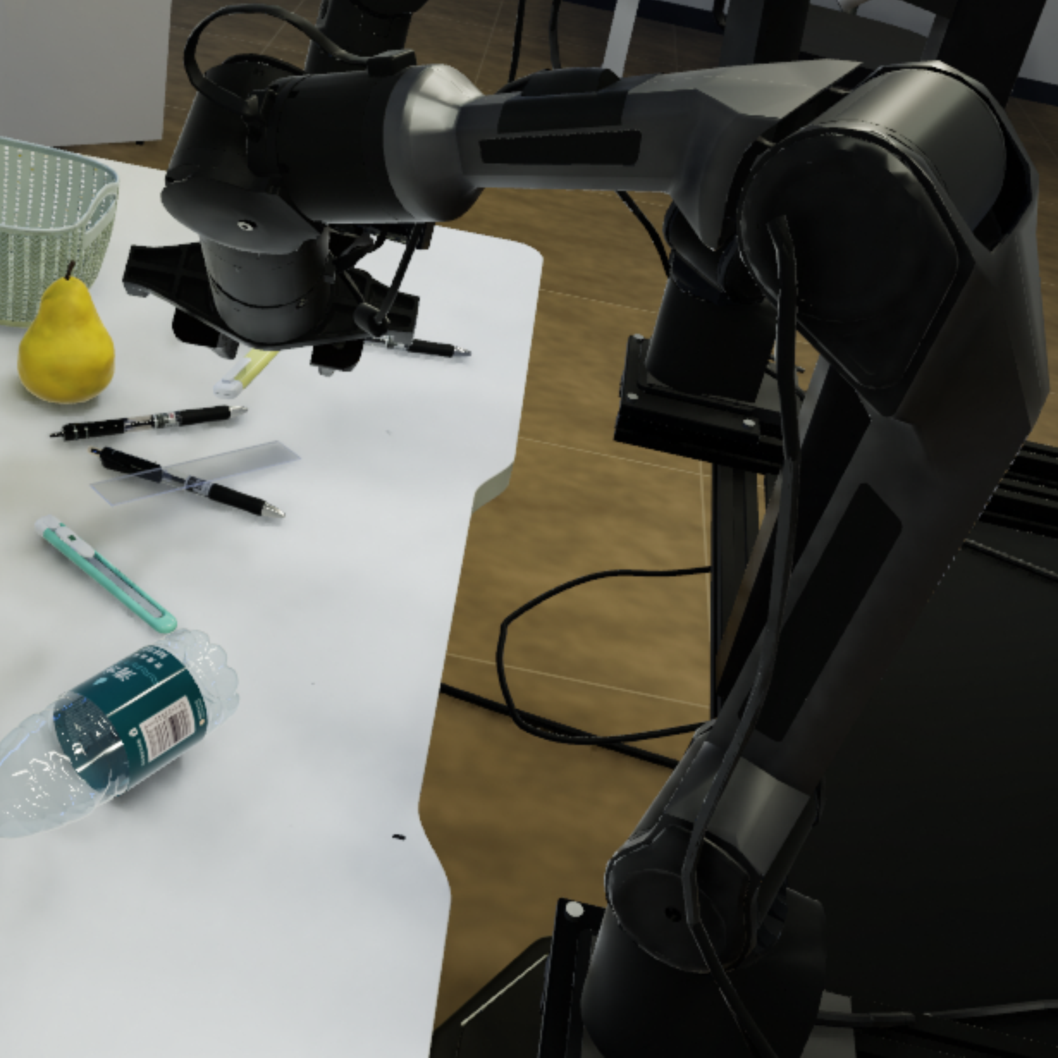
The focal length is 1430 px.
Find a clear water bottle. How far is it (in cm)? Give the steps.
Position in the image: (4, 797)
Endpoints: (61, 695), (122, 792)
Apparent span = √((122 - 61)² + (792 - 695)²) = 115 px
Real span ≈ 5.8 cm
Depth = focal length · real span / apparent span = 1430 · 5.8 / 115 = 72.1 cm
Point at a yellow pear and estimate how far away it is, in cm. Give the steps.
Position in the image: (69, 338)
Endpoints: (39, 303), (85, 400)
Apparent span = √((85 - 39)² + (400 - 303)²) = 107 px
Real span ≈ 7.6 cm
Depth = focal length · real span / apparent span = 1430 · 7.6 / 107 = 101.6 cm
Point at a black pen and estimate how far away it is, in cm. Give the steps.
Position in the image: (221, 412)
Endpoints: (44, 435), (247, 410)
Apparent span = √((247 - 44)² + (435 - 410)²) = 205 px
Real span ≈ 14.8 cm
Depth = focal length · real span / apparent span = 1430 · 14.8 / 205 = 103.2 cm
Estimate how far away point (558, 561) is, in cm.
222.8
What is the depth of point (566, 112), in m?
0.471
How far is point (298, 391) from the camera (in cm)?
111.3
